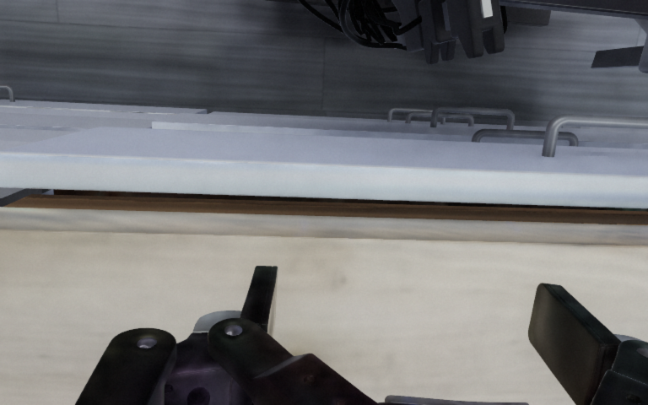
> am i left of the drawer at (488, 132)
yes
> am i left of the point at (225, 299)
no
> am i left of the point at (98, 145)
no
